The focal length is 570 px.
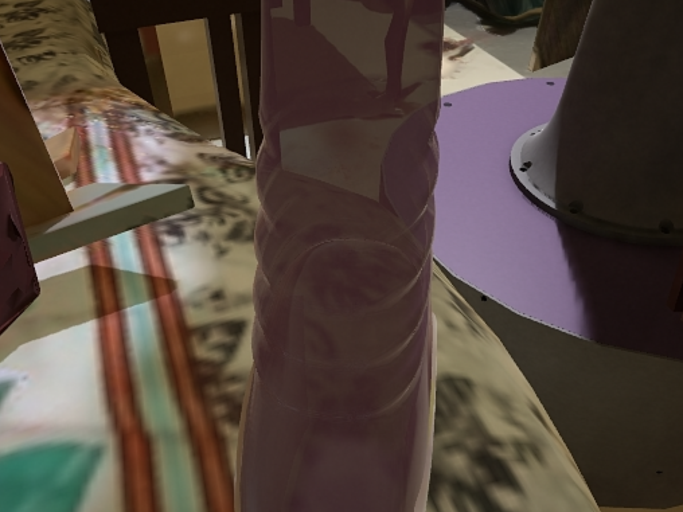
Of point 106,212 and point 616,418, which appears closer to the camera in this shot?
point 106,212

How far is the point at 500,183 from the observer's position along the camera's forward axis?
0.674 m

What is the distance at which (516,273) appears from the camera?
55.7 cm

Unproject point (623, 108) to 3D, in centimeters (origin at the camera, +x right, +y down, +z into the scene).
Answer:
(27.0, -14.2, 55.9)

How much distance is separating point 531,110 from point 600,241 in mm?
287

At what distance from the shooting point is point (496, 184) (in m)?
0.672

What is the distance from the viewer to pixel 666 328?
0.506m

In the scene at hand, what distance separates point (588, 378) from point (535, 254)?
5.06 inches

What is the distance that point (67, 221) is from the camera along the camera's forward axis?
27.3cm

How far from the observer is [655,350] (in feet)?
1.599

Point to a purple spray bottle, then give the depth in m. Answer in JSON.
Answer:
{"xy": [297, 442], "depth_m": 0.105}

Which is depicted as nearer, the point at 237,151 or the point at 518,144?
the point at 518,144

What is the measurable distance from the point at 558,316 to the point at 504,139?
0.315 m

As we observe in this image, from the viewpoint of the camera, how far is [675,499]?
0.627 metres

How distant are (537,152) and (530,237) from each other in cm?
12.8

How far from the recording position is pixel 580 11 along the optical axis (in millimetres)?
1443

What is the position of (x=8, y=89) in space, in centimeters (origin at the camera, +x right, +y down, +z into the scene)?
(-14.3, -7.2, 23.9)

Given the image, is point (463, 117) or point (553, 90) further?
point (553, 90)
